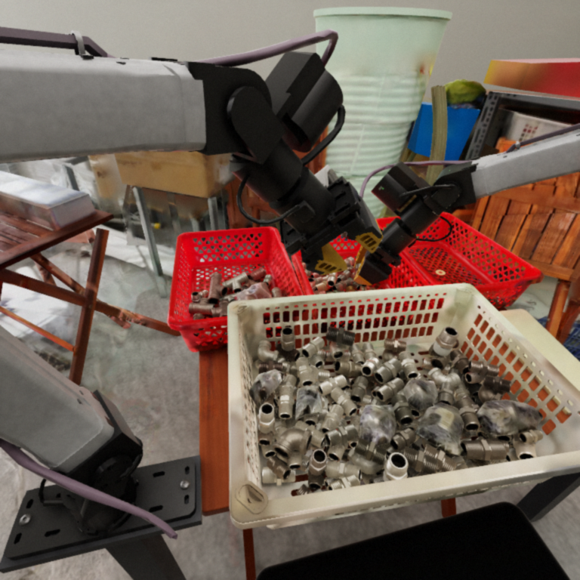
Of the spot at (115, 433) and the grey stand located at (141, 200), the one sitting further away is the grey stand located at (141, 200).
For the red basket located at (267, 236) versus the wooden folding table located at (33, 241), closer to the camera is the red basket.
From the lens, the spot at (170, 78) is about 8.4 inches away.
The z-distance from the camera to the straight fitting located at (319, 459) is 16.0 inches.
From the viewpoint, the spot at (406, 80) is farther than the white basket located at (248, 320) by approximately 20.4 inches.
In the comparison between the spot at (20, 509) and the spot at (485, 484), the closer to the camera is the spot at (485, 484).
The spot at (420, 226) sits 24.3 inches from the camera.
